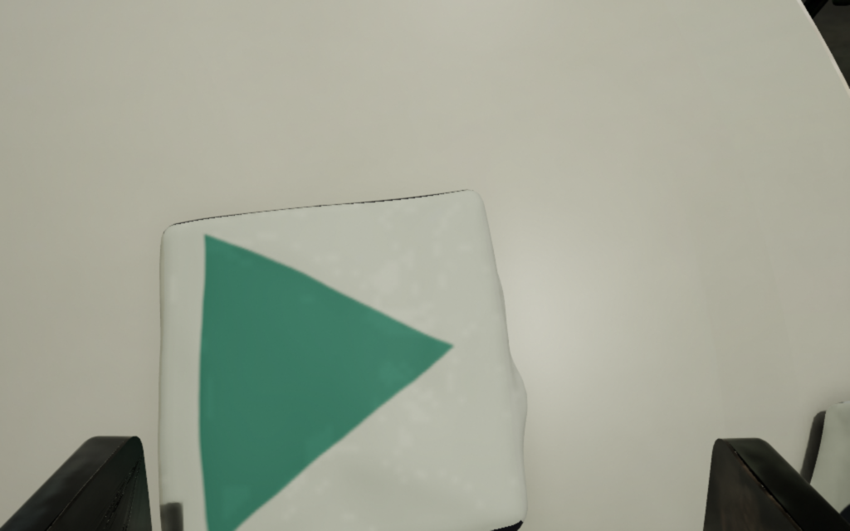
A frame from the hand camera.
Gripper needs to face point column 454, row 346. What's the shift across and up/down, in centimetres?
0.6 cm to the right, 0.5 cm up
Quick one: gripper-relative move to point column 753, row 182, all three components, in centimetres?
12.3 cm to the right, 2.7 cm up, 14.3 cm forward
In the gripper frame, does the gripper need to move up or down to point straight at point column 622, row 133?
Up
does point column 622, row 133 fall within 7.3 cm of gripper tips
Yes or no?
No
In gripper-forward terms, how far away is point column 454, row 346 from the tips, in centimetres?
3.3 cm
